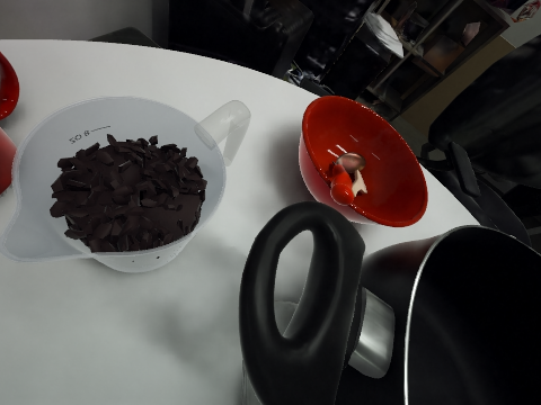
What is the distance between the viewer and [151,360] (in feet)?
0.427

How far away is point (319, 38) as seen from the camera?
112.8cm

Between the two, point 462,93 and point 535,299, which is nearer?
point 535,299

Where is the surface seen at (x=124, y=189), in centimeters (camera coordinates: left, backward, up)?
(7.6, -10.5, 0.7)

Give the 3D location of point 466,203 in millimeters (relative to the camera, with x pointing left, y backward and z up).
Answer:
(-779, -942, -3)

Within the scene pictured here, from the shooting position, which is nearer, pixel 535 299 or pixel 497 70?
pixel 535 299

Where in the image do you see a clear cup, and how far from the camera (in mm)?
[30, 164], 81 mm

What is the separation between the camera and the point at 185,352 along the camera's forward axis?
14.0 centimetres

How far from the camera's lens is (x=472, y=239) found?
6.70 inches

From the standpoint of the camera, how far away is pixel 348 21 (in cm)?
104.4

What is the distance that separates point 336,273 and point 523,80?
1234 millimetres

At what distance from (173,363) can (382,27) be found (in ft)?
5.908

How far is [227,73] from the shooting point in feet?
0.916

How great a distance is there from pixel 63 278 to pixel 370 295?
0.581 ft

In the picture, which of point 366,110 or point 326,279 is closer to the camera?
point 326,279

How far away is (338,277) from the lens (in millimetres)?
83

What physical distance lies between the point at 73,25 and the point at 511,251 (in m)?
0.980

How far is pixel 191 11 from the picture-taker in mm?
664
